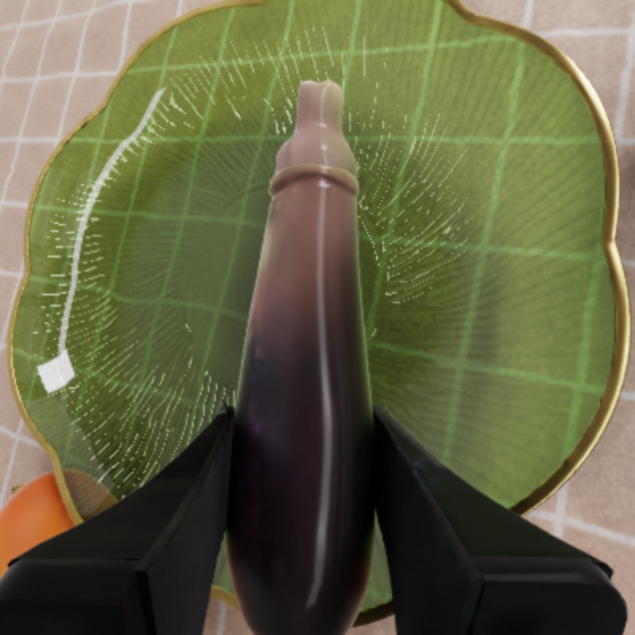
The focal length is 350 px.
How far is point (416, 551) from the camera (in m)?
0.071
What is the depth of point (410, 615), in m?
0.072
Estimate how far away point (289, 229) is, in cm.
10.4
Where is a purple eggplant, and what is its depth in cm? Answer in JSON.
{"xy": [311, 373], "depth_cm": 9.5}
